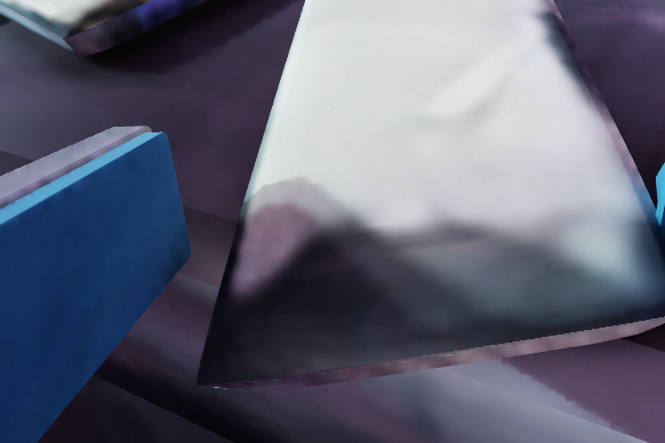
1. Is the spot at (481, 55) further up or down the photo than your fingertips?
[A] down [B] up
[B]
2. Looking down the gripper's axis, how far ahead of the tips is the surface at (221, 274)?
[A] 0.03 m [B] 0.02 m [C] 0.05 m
[A]
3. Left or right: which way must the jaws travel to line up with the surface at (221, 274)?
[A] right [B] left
[B]
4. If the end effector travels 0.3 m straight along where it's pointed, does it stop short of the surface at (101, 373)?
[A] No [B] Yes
[A]
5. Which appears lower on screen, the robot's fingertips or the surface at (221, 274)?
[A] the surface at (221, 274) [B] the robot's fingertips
[A]
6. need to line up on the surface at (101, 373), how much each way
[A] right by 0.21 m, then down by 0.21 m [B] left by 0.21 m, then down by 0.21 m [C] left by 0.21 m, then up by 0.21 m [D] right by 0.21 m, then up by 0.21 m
[B]
